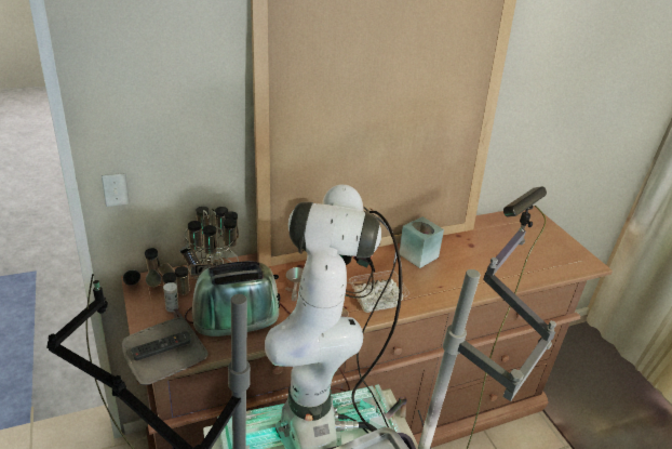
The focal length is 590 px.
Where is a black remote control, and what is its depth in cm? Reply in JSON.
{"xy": [165, 342], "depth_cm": 175.1}
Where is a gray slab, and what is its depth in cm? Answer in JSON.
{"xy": [185, 353], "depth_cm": 174.9}
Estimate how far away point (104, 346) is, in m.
2.176
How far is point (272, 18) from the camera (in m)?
1.714
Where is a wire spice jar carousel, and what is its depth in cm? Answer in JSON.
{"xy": [217, 254], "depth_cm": 209.3}
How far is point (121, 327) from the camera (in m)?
2.175
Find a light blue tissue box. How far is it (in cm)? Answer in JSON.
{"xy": [415, 248], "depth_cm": 218.3}
